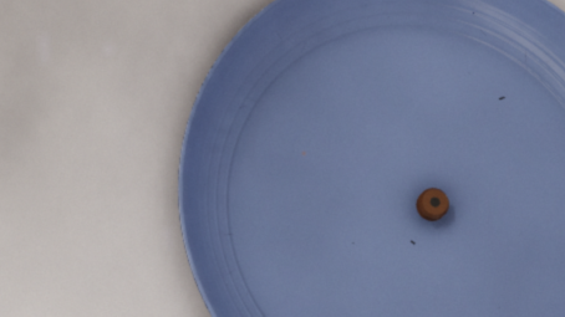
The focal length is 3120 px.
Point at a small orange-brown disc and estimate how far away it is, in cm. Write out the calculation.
Pixel: (428, 208)
Opposite edges: (421, 216), (444, 192)
Size in the image = sqrt((444 - 421)**2 + (216 - 192)**2) = 33 px
Physical size ~ 1.3 cm
Depth = focal length * physical size / size in the image = 3120 * 1.3 / 33 = 122.9 cm
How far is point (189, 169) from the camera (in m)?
1.17
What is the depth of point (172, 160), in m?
1.19
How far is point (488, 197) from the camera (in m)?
1.20
